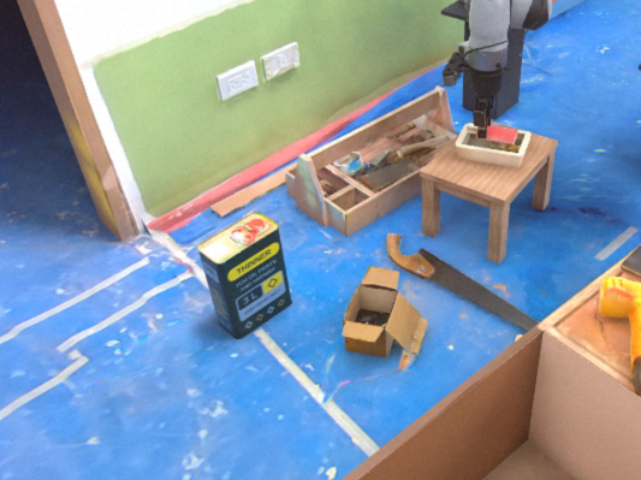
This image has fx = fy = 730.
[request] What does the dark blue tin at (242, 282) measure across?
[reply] 0.18 metres
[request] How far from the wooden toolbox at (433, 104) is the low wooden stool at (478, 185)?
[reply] 0.47 metres
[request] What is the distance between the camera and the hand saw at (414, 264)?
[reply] 1.81 metres
